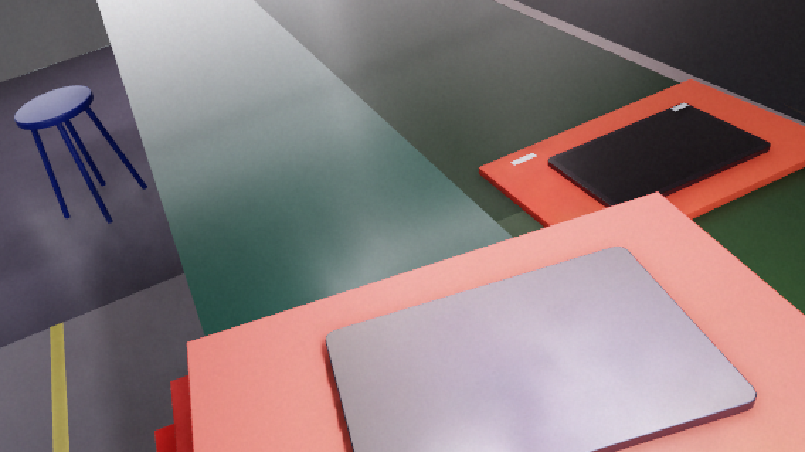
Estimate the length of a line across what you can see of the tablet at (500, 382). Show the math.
Actual span ≈ 25.2 cm
Edges: (347, 430), (695, 323)
Span in the image = √((695 − 347)² + (430 − 323)²) = 364 px
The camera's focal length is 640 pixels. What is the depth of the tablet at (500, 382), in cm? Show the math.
Depth = focal length × actual span ÷ span in the image = 640 × 25.2 ÷ 364 = 44.3 cm
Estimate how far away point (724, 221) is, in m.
0.83
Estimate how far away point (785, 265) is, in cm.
75.1
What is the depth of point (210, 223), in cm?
106.3
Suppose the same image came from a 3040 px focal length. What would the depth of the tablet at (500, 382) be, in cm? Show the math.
Depth = focal length × actual span ÷ span in the image = 3040 × 25.2 ÷ 364 = 210.5 cm
